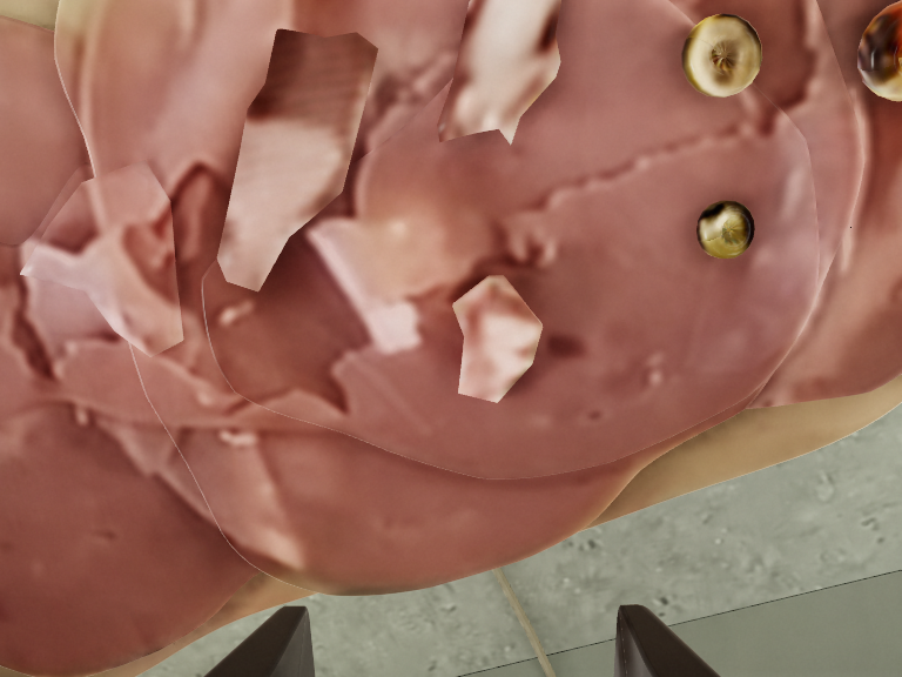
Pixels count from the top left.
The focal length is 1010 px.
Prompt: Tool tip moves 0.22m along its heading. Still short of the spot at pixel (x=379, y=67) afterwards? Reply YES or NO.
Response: NO

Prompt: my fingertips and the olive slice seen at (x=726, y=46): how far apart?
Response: approximately 0.126m

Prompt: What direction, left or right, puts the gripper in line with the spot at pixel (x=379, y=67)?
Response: left

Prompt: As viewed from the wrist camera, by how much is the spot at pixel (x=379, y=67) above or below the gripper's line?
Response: up by 0.046m

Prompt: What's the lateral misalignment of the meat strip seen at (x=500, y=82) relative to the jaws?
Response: right by 0.006m

